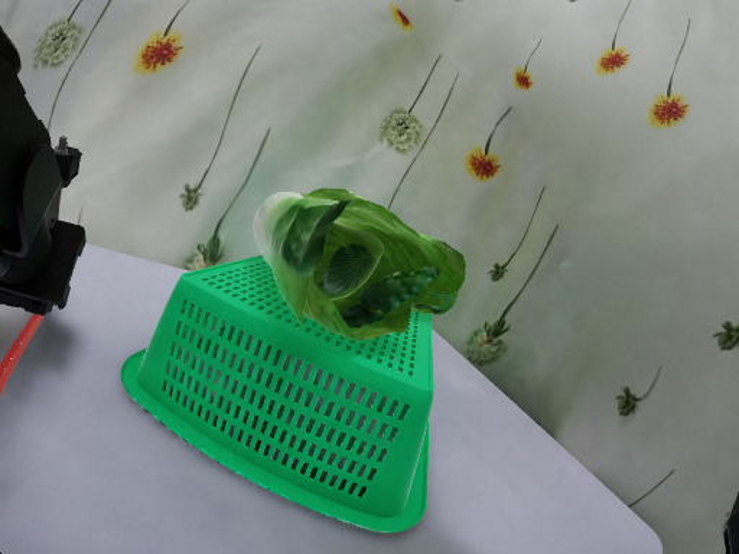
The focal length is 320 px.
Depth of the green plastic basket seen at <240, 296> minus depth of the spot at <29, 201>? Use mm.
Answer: 119mm
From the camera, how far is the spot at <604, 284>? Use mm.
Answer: 365mm
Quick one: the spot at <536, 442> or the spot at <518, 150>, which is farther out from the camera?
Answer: The spot at <518, 150>
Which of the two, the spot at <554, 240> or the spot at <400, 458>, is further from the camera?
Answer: The spot at <554, 240>
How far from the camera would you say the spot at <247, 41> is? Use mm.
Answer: 329mm
